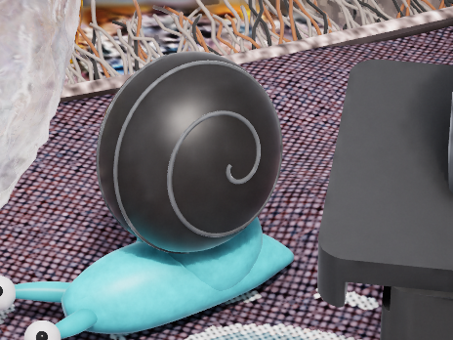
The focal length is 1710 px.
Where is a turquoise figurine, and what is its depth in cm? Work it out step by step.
Position in the image: (217, 177)
Endpoints: (95, 333), (264, 91)
Size in the image = √((264 - 95)² + (333 - 91)²) = 295 px
Real size ≈ 9.6 cm
Depth = focal length · real size / size in the image = 1710 · 9.6 / 295 = 55.6 cm
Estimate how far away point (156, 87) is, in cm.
52.6
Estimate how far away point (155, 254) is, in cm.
55.5
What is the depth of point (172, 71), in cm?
52.8
